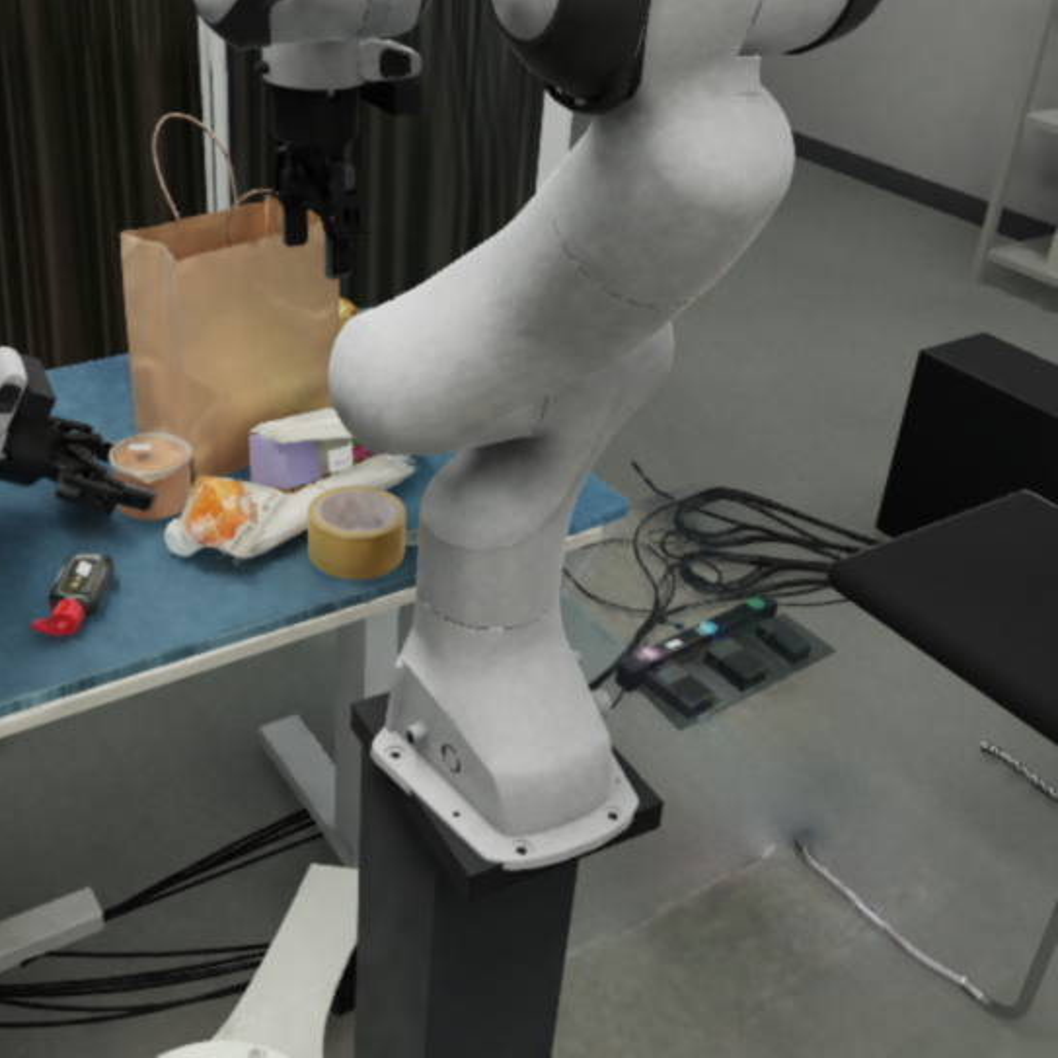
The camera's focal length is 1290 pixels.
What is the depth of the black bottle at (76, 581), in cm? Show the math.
Actual size ≈ 4.9 cm
Edges: (58, 573), (105, 594)
Size in the image = √((105 − 58)² + (594 − 573)²) = 51 px
Depth = focal length × actual size / size in the image = 1290 × 4.9 / 51 = 123.9 cm
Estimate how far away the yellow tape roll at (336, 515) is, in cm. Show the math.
Actual size ≈ 9.5 cm
Edges: (308, 531), (405, 531)
Size in the image = 405 − 308 = 97 px
Depth = focal length × actual size / size in the image = 1290 × 9.5 / 97 = 126.3 cm
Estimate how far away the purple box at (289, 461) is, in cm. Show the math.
Actual size ≈ 7.3 cm
Edges: (249, 461), (319, 461)
Size in the image = 319 − 249 = 70 px
Depth = focal length × actual size / size in the image = 1290 × 7.3 / 70 = 134.5 cm
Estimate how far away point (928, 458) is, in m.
2.58
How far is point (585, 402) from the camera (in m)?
0.88
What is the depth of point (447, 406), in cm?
81.9
